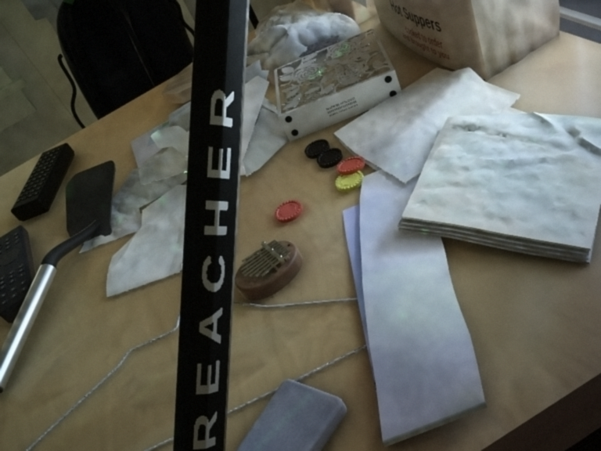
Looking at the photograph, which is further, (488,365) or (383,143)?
(383,143)

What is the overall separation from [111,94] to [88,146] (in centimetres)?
53.7

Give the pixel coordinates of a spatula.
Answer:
(89, 211)

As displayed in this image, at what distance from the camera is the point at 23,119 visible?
1.797 meters

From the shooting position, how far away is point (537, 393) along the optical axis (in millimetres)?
398

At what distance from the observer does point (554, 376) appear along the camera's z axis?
402 millimetres

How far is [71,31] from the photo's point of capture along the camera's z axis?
4.512 feet

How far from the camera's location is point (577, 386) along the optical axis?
39.1 cm

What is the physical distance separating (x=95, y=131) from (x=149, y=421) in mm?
682

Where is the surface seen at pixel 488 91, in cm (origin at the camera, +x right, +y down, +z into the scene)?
(20.6, -14.7, 64.1)

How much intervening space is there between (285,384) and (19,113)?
1.617 m

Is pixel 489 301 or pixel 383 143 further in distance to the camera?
pixel 383 143

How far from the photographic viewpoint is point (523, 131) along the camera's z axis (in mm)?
558

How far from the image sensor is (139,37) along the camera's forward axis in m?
1.431

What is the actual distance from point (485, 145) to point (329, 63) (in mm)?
312

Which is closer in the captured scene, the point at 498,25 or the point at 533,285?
the point at 533,285

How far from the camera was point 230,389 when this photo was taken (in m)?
0.504

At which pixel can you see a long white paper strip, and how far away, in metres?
(425, 391), 0.409 metres

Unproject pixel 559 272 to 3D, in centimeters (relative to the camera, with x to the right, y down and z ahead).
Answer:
(20.4, 3.7, 46.0)
